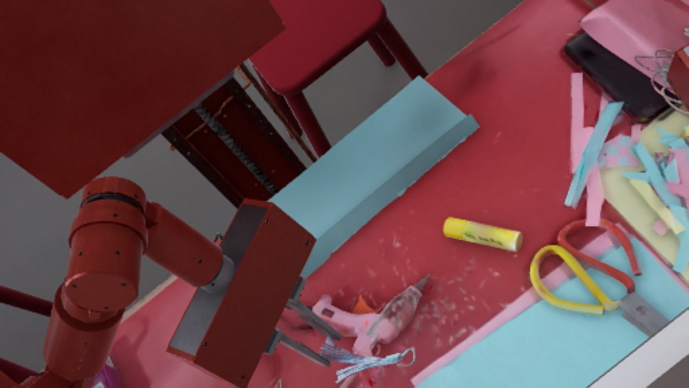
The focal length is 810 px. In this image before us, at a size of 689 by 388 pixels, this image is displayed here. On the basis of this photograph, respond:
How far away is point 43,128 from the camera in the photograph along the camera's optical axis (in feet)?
2.621

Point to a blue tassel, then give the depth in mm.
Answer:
[392, 359], 794 mm

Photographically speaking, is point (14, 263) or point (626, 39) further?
point (14, 263)

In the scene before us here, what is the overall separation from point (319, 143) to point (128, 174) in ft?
2.643

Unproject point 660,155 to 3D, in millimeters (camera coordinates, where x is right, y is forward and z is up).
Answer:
(368, 942, 45)

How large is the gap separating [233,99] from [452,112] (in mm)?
381

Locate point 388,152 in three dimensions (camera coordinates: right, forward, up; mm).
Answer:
(59, 1093, 56)

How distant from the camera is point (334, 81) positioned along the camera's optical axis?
222.0 cm

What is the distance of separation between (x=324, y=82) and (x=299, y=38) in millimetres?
537

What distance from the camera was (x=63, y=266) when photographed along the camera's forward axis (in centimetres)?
226.0

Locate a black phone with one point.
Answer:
(626, 88)

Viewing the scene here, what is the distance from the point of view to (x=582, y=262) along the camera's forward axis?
2.990 ft

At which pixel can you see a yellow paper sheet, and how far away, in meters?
(641, 213), 0.923 meters

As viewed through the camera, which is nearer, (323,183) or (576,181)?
(576,181)

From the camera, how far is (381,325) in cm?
94.3

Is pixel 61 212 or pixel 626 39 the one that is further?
pixel 61 212

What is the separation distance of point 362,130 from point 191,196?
46.14 inches

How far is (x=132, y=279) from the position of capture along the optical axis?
0.601m

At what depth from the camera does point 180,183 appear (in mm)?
2247

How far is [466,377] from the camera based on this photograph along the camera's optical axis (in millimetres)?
900

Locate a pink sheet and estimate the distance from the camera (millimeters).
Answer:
[512, 313], 922 millimeters
